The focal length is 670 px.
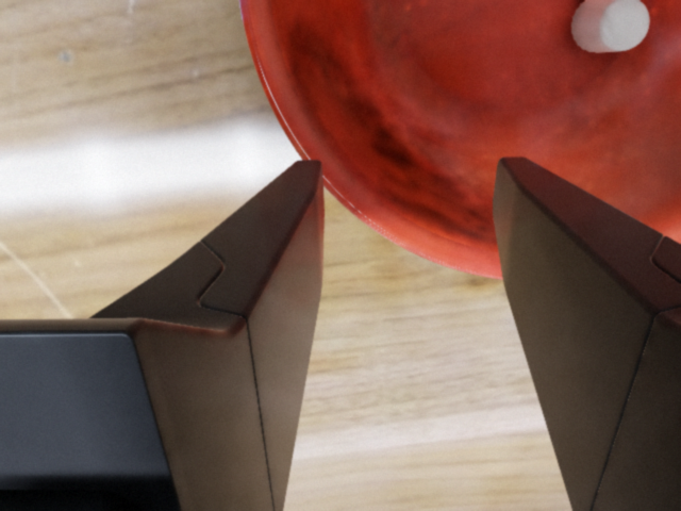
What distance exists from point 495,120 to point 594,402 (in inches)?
6.12

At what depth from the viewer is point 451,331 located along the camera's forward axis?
0.830 ft

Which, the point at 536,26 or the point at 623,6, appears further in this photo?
the point at 536,26

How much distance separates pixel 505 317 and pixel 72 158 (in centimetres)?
16.3

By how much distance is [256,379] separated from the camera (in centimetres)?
6.9

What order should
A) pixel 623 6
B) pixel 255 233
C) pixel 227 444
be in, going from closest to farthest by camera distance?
pixel 227 444, pixel 255 233, pixel 623 6

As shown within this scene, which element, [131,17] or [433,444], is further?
[433,444]

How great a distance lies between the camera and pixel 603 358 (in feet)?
0.242

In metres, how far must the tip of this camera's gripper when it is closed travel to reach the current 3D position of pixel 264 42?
0.070

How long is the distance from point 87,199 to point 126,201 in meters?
0.013

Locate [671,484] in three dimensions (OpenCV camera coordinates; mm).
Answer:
(31, 21, 62)

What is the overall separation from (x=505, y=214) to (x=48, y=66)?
6.70 inches

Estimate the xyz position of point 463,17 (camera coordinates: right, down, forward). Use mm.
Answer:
(38, -74, 209)

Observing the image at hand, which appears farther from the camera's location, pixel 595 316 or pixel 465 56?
pixel 465 56

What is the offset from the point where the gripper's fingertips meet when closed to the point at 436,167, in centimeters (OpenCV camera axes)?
(1.8, -1.6, 9.4)

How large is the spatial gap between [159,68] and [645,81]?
0.154 m

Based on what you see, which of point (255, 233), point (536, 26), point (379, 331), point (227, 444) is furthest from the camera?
point (379, 331)

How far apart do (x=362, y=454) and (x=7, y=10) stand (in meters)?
0.200

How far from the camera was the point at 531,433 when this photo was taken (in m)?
0.270

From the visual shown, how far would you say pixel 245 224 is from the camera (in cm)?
8.4

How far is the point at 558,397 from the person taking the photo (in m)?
0.088

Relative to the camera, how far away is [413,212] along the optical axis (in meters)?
0.184

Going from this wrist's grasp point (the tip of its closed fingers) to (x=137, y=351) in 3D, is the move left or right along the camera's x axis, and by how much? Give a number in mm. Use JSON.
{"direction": "left", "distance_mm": 24}

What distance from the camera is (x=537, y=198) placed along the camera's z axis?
0.090m

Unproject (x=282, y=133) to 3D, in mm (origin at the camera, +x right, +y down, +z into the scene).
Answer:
(-19, -41, 225)

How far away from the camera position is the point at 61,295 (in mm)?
239

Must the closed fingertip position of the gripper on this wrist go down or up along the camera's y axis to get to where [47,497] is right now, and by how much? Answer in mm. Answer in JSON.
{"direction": "down", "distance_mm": 28}
